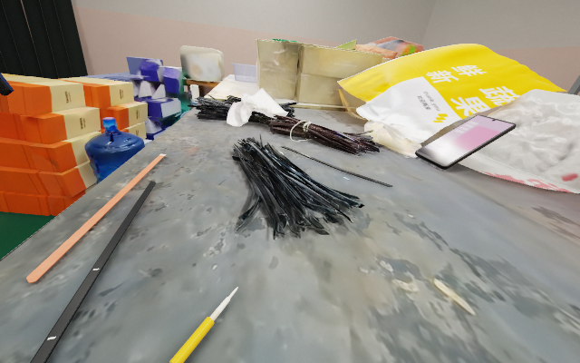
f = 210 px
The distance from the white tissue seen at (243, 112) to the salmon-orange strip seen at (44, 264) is 44.6 centimeters.
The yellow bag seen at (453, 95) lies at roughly 56.5 centimeters from the camera.
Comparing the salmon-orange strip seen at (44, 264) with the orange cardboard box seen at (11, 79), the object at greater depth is the orange cardboard box.
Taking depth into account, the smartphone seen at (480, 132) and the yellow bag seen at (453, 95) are 20.5 centimeters apart.
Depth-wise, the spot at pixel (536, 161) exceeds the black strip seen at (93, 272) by 26.5 centimeters.
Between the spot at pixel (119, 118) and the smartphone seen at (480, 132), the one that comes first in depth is the smartphone seen at (480, 132).
